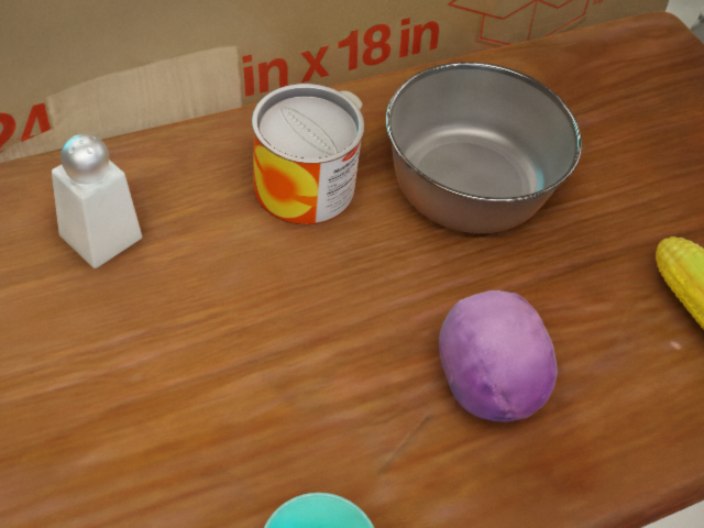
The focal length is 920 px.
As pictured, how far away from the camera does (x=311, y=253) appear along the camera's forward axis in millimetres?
548

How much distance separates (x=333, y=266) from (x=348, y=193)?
48 mm

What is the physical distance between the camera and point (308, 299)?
1.729 feet

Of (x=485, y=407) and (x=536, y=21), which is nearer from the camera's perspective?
(x=485, y=407)

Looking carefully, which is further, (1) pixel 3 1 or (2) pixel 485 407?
(1) pixel 3 1

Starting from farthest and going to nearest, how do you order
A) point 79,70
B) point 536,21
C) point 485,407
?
point 536,21, point 79,70, point 485,407

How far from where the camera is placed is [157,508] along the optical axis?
1.455 ft

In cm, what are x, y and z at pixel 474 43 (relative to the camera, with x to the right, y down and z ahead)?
(9.5, -17.0, 71.1)

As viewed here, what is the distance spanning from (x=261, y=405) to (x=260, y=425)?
12mm

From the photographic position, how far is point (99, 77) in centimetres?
58.6

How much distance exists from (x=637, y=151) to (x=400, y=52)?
18.6 cm

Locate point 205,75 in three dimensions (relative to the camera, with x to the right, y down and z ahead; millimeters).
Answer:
(-100, -128, 620)

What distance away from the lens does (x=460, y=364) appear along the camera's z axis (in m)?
0.463

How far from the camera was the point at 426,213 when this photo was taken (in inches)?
22.08

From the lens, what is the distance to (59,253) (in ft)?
1.742

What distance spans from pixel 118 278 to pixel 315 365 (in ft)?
0.412

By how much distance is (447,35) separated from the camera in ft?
2.273
